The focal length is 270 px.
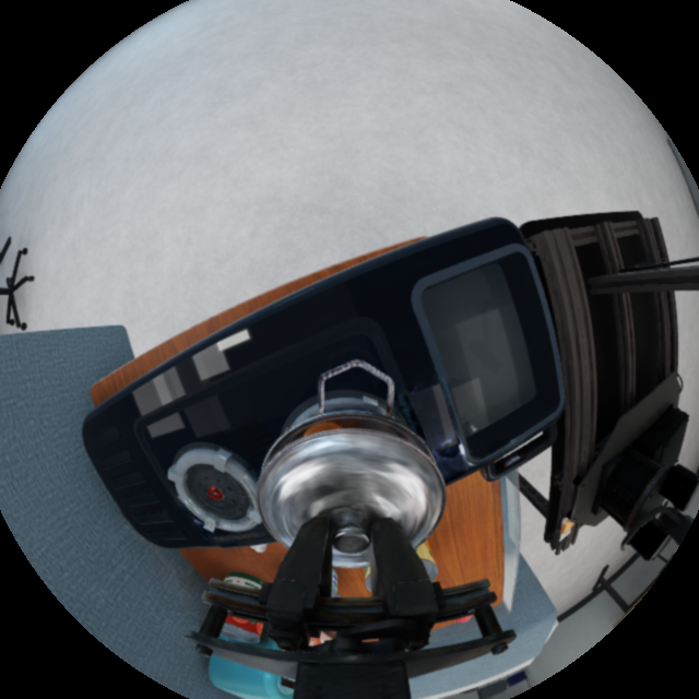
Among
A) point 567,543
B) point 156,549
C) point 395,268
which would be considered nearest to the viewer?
point 395,268

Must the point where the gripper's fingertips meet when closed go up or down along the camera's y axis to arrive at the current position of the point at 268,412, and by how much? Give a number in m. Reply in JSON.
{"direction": "up", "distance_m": 0.041}

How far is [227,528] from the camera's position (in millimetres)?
171

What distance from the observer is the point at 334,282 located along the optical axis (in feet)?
0.512

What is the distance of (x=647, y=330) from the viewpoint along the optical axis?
0.764ft

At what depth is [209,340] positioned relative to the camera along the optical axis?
16.1 cm

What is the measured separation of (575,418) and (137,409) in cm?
41.9

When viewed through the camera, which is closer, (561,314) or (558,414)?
(558,414)

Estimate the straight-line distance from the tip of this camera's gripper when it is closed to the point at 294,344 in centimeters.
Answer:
11.1

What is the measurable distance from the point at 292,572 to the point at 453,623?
1.612ft

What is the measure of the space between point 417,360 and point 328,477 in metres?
0.092

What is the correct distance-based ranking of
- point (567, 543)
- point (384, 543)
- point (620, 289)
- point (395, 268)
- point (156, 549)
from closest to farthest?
point (384, 543)
point (395, 268)
point (620, 289)
point (156, 549)
point (567, 543)

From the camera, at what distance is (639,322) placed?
9.12 inches

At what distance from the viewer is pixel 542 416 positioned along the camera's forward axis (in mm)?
170

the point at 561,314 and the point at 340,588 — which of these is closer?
the point at 561,314

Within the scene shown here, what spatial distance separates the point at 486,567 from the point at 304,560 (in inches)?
13.40

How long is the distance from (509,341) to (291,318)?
0.173 m

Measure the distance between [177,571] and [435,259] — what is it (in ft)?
1.513

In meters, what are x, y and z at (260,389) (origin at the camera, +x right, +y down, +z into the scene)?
(-0.058, 0.026, 0.165)

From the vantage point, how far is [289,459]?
0.106m

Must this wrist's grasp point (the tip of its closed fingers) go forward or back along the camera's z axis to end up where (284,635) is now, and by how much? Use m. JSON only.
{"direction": "back", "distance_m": 0.055}

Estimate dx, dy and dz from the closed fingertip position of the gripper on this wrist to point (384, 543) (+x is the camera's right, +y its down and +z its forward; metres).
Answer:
(0.013, -0.009, -0.016)

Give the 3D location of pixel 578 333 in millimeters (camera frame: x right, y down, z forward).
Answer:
(226, -16, 193)

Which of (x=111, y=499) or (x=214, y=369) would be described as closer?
(x=214, y=369)

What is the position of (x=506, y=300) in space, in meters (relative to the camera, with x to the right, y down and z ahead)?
(0.129, -0.040, 0.190)

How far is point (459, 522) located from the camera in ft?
0.737

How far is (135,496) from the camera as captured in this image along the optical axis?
17.4cm
